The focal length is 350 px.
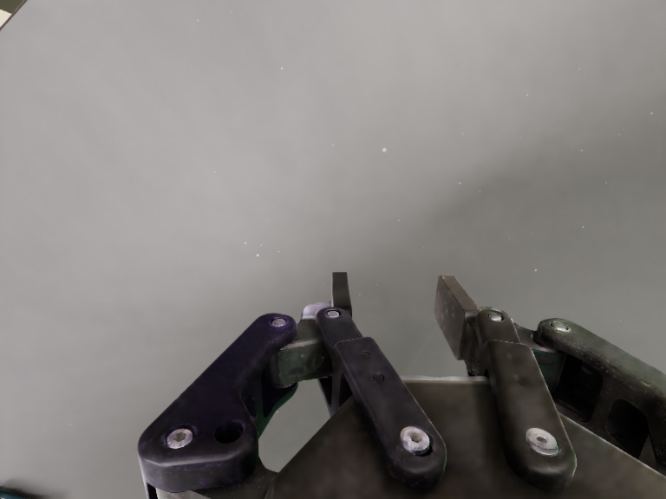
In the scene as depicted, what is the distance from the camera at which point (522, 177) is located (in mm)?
250

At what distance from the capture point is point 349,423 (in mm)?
80

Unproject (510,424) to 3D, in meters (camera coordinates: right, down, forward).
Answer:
(0.037, 0.037, 0.074)

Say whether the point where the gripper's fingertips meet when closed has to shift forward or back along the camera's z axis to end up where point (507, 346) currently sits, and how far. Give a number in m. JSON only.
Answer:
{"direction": "back", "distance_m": 0.072}

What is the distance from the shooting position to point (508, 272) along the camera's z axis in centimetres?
27.1

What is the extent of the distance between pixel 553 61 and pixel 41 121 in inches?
13.43

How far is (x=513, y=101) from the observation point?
0.770 ft

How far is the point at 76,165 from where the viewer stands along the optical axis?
24.4 cm

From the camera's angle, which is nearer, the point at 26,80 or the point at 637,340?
the point at 26,80

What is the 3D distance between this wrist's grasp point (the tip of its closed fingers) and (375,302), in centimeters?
11.1

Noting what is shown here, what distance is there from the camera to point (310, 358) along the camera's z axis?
0.383 feet

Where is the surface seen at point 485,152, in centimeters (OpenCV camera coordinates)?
(10.6, -6.8, 24.4)

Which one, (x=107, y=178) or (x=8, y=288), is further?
(x=8, y=288)

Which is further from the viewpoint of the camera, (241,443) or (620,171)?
(620,171)

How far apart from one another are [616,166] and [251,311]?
0.287 metres

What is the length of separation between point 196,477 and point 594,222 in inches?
11.76

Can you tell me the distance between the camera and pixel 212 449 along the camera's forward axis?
70 millimetres

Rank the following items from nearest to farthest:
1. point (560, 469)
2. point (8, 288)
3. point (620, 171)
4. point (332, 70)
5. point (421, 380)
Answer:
point (560, 469)
point (421, 380)
point (332, 70)
point (620, 171)
point (8, 288)

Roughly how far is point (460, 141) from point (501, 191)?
0.048 meters

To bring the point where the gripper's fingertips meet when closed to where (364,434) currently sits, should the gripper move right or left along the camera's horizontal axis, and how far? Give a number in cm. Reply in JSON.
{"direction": "left", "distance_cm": 2.1}

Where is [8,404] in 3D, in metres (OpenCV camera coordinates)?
(-0.281, 0.134, 0.304)

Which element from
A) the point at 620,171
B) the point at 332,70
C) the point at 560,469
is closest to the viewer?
the point at 560,469

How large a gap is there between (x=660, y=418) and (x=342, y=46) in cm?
23.2

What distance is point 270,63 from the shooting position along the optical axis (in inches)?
8.92

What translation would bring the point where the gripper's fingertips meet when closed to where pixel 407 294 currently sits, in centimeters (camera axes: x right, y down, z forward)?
(3.1, 1.6, 10.6)

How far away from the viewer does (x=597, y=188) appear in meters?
0.253

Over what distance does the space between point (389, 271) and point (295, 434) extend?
175 millimetres
